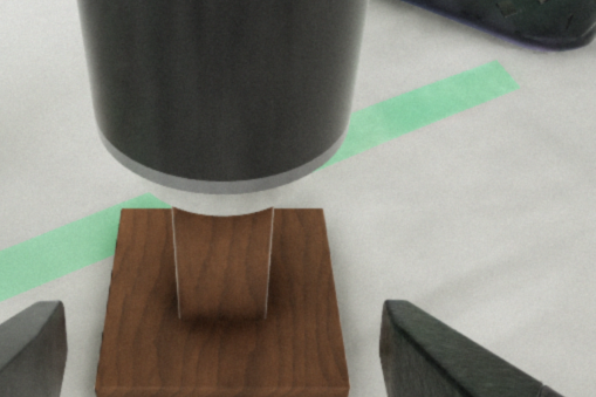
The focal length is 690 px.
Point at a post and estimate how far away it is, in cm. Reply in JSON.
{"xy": [251, 279], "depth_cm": 16.4}
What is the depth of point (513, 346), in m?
0.180
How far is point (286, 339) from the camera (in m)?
0.171
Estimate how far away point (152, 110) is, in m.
0.114
